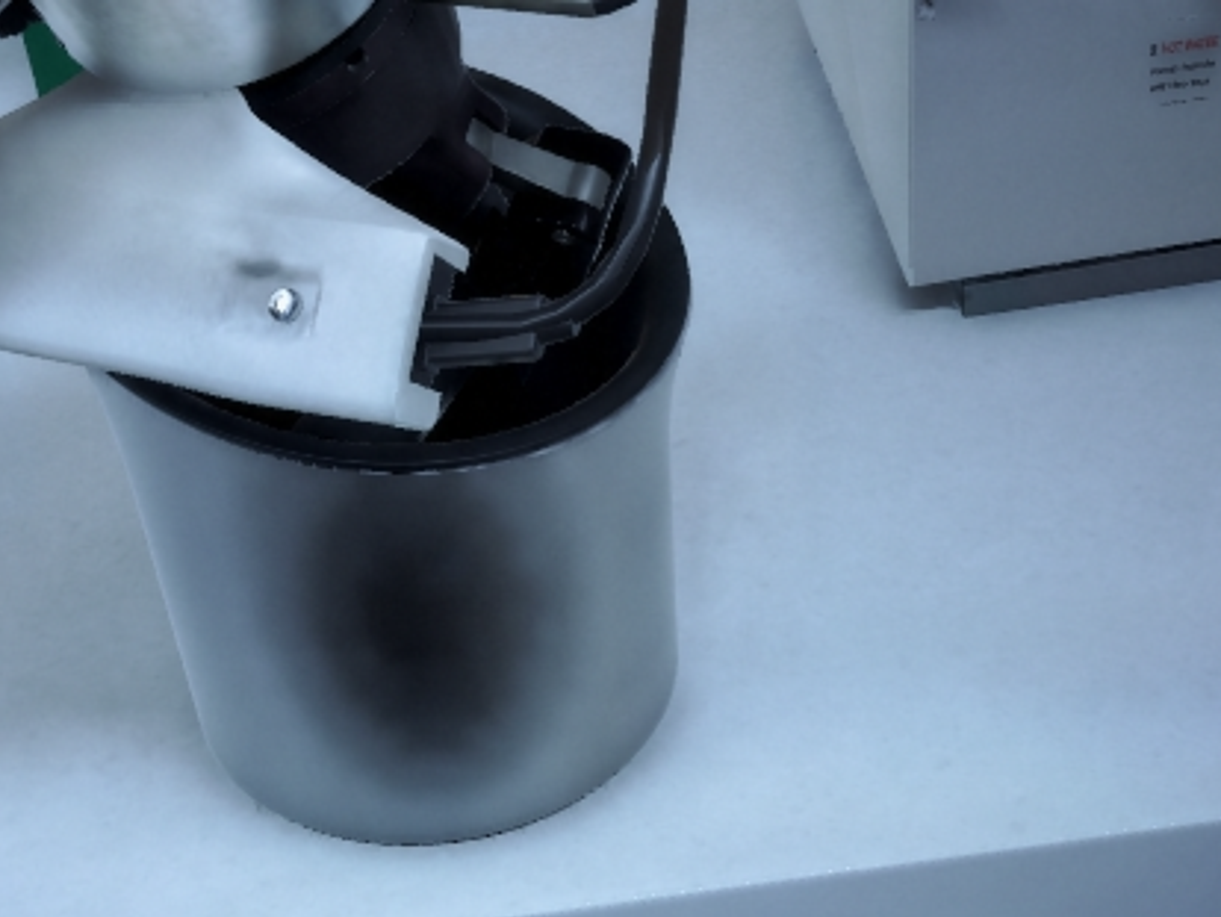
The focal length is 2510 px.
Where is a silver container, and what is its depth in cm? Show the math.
Position in the image: (464, 602)
Edges: (170, 619), (675, 547)
Size in the image = √((675 - 170)² + (619 - 547)²) = 510 px
Physical size ≈ 14.0 cm
Distance = focal length · physical size / size in the image = 2510 · 14.0 / 510 = 68.9 cm
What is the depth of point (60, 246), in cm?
50.6
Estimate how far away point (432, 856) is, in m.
0.705
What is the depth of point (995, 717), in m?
0.714
